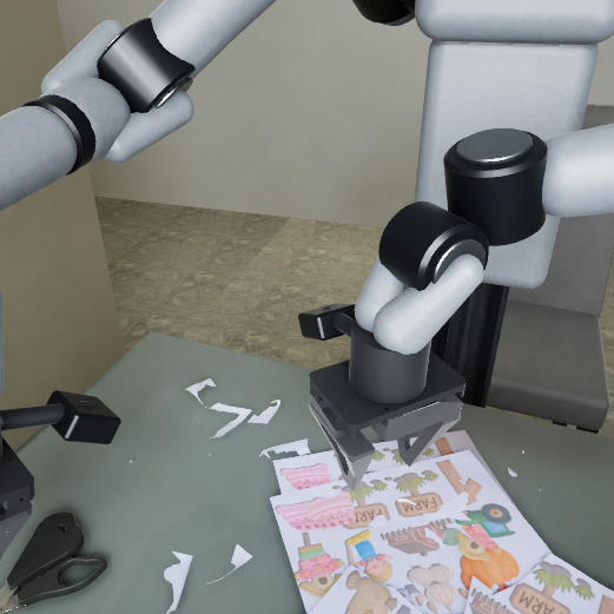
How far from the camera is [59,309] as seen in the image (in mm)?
1484

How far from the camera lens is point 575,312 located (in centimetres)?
143.0

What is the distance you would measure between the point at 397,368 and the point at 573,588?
0.781ft

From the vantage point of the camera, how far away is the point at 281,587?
1.498 feet

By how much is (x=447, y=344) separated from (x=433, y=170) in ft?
1.14

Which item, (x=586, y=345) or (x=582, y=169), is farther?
(x=586, y=345)

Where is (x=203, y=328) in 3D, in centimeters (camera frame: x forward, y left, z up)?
(225.2, 41.2, -8.4)

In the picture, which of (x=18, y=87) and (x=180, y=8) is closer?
(x=180, y=8)

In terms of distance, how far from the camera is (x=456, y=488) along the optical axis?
536 millimetres

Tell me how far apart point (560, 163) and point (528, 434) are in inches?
13.89

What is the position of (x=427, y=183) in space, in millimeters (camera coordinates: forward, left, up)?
(672, -142, 146)

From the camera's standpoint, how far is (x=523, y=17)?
536 millimetres

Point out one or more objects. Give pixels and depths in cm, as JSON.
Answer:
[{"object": "white paper scrap", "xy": [176, 580], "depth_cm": 45.8}, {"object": "sticker sheet", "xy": [393, 543], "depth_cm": 48.4}, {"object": "black handled scissors", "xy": [46, 537], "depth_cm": 48.4}]

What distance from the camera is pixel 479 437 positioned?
1.988ft

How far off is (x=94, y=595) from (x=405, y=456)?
0.901 feet

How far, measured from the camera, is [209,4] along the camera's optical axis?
524 millimetres

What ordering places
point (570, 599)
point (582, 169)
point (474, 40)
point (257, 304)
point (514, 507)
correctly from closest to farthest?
1. point (582, 169)
2. point (570, 599)
3. point (514, 507)
4. point (474, 40)
5. point (257, 304)

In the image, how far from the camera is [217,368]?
2.344 ft
